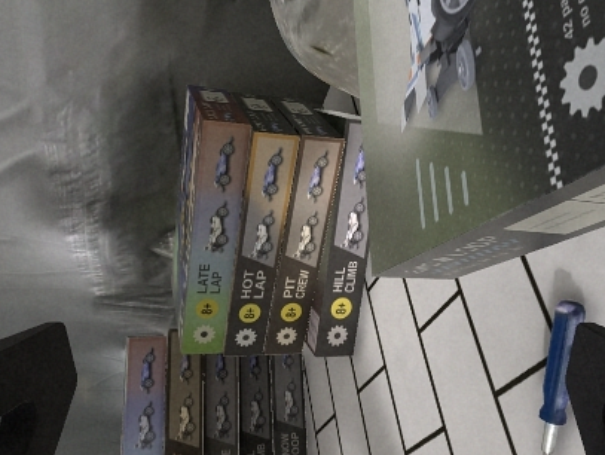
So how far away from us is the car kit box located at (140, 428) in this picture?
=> 64.1 centimetres
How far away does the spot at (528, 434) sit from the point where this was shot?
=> 32.8 centimetres
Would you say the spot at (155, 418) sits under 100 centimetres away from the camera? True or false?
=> true
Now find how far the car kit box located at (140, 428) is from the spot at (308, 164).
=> 35.4 centimetres
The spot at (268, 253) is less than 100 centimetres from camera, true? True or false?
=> true
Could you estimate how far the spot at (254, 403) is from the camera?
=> 68.3 centimetres
